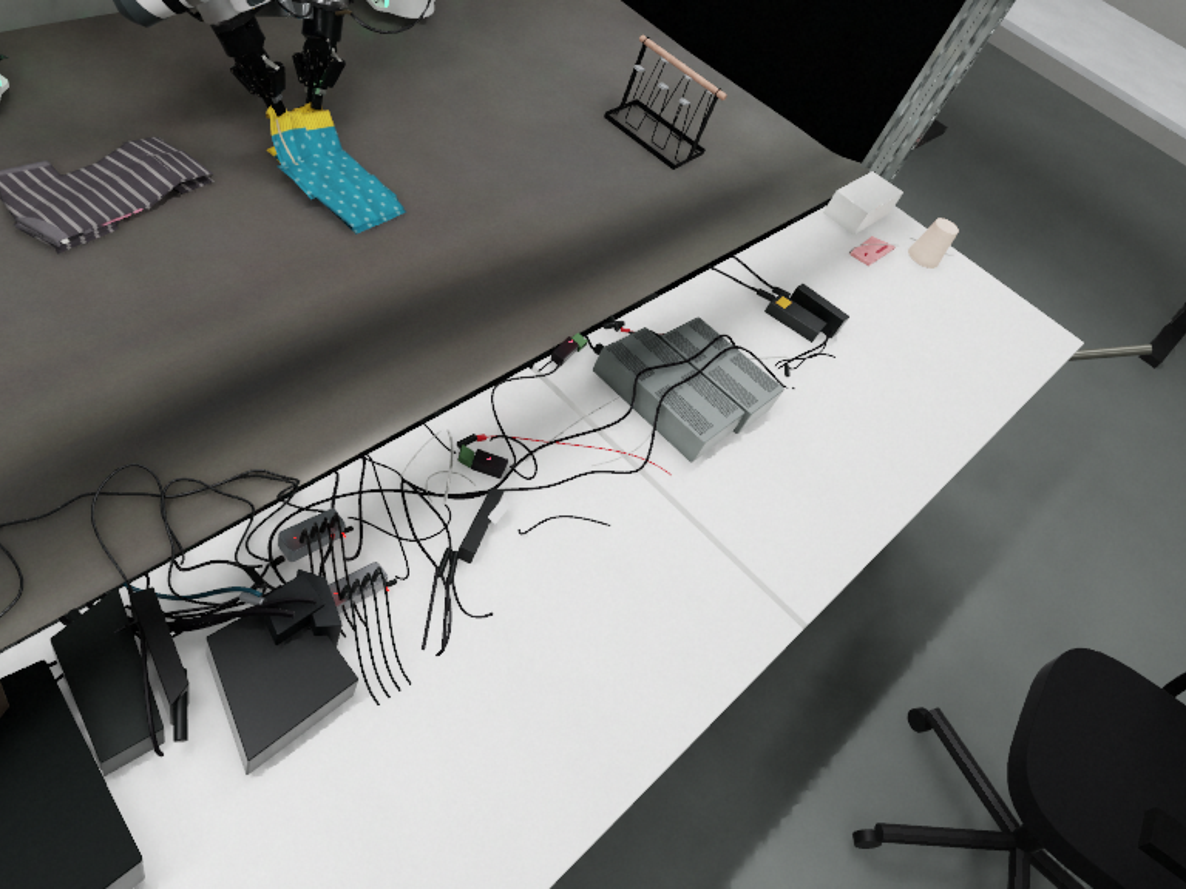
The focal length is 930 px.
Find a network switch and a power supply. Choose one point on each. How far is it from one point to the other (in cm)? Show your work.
Network switch: at (102, 659), depth ≈ 108.6 cm
Power supply: at (748, 388), depth ≈ 163.8 cm
Difference across the image ≈ 96.9 cm
Depth difference = 163.8 − 108.6 = 55.2 cm
Distance = √(difference across the image² + depth difference²) = √(96.9² + 55.2²) = 111.5 cm
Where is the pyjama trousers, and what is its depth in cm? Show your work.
Position in the image: (320, 165)
Edges: (283, 114), (373, 226)
Size in the image = √((373 − 283)² + (226 − 114)²) = 144 px
Physical size ≈ 26.2 cm
Distance = focal length × physical size ÷ size in the image = 930 × 26.2 ÷ 144 = 169.2 cm
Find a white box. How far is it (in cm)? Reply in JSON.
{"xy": [853, 201], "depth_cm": 211.3}
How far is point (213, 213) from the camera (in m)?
1.660
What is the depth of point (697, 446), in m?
1.546
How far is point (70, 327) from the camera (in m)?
1.424
